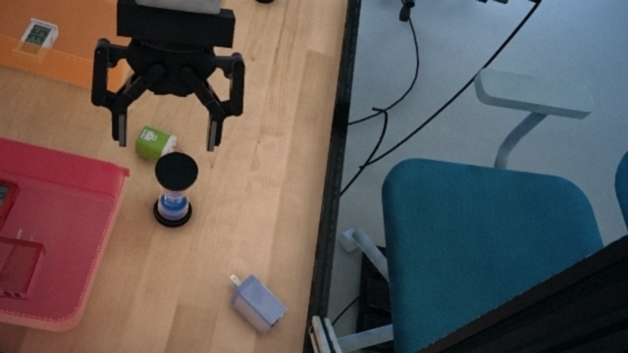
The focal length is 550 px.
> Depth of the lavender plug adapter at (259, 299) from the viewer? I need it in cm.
59.8 cm
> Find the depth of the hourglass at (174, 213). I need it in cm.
64.1 cm
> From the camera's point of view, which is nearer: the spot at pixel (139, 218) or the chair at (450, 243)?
the spot at pixel (139, 218)
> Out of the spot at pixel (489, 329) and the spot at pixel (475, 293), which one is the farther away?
the spot at pixel (475, 293)
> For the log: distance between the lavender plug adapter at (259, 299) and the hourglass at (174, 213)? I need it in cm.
14.5 cm
